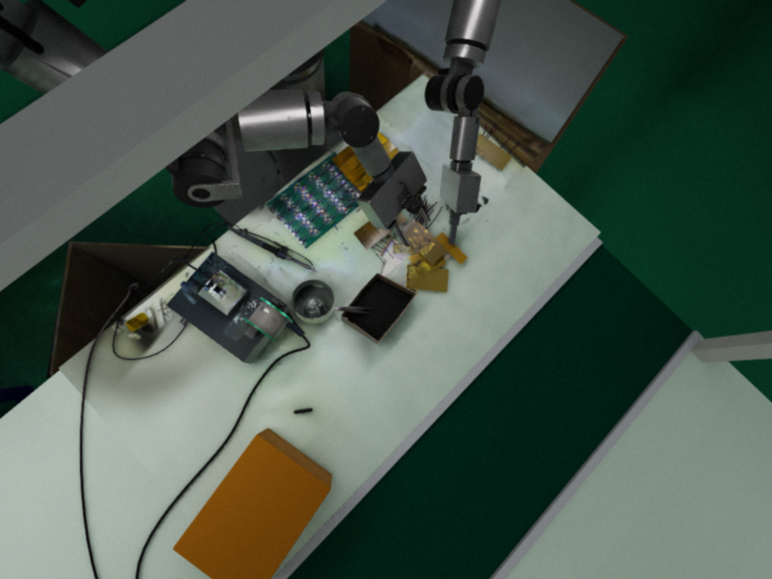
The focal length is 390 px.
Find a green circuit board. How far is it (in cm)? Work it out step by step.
Pixel: (314, 222)
Edge pixels: (284, 227), (347, 177)
Span in the image = sqrt((347 - 284)^2 + (227 - 177)^2) = 80 px
Physical span ≈ 19.3 cm
Depth = focal length * physical span / span in the image = 390 * 19.3 / 80 = 94.1 cm
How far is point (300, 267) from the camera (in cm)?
88.0
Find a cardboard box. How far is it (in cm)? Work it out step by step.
Pixel: (375, 324)
Edge pixels: (358, 331), (397, 283)
Span in the image = sqrt((397 - 358)^2 + (331 - 283)^2) = 62 px
Physical span ≈ 13.5 cm
Depth = focal length * physical span / span in the image = 390 * 13.5 / 62 = 84.9 cm
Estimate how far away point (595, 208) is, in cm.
185.6
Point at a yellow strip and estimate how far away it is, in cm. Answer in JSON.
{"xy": [414, 237], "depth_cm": 89.7}
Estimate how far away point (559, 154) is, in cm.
189.4
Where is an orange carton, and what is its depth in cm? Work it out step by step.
Pixel: (277, 506)
Edge pixels: (217, 487), (294, 543)
Span in the image = sqrt((294 - 217)^2 + (543 - 487)^2) = 95 px
Physical span ≈ 16.7 cm
Depth = focal length * physical span / span in the image = 390 * 16.7 / 95 = 68.6 cm
